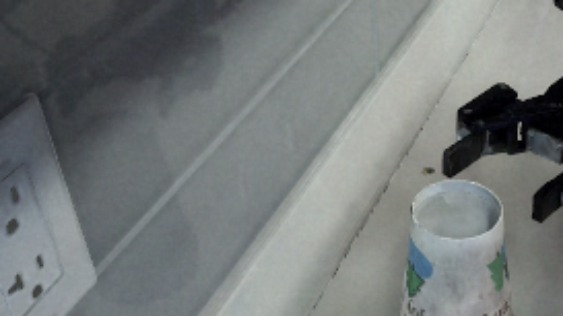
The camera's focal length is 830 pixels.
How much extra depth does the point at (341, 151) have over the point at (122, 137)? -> The front-to-back separation from the point at (122, 137) back to the point at (341, 151) is 25.0 cm.
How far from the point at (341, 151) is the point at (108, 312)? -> Between the point at (108, 312) and the point at (341, 151), the distance is 28.1 cm.
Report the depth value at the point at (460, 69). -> From the viewpoint of this photo, the point at (460, 69) is 94.8 cm away.
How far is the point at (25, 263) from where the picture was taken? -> Seen from the camera, the point at (25, 263) lies at a depth of 38.3 cm.
